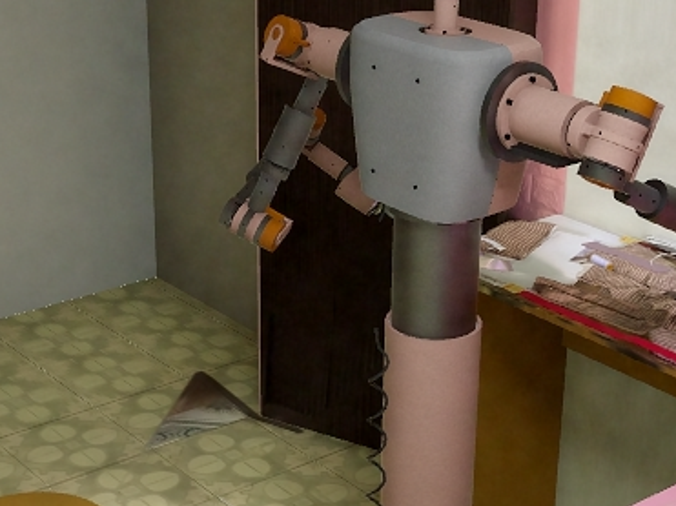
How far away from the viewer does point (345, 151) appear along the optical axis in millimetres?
3541

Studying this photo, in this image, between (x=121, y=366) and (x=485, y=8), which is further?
(x=121, y=366)

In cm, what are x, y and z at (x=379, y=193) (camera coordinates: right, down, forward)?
(7.3, -10.3, 248.9)

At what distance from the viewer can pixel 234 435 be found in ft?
12.72

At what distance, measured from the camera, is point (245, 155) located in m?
4.33

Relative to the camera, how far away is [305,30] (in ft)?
8.80

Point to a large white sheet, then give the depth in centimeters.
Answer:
[556,261], 302.6 centimeters

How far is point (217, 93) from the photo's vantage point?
14.335 feet

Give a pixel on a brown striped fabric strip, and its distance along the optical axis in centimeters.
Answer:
[625,315], 276.3 centimeters

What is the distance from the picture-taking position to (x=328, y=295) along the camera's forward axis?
12.155 ft

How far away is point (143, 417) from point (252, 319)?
25.39 inches

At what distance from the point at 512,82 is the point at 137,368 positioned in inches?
88.49

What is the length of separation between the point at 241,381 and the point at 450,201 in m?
1.92

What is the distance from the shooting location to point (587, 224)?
3.24 metres

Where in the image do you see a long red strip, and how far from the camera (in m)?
(669, 354), 2.595 m

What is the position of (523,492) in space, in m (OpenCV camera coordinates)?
(0.445, 0.573, 3.429)

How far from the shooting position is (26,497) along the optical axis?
8.909 feet

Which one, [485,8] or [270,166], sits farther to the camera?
[485,8]

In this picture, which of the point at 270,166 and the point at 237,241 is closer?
the point at 270,166

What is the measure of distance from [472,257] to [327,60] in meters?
0.45
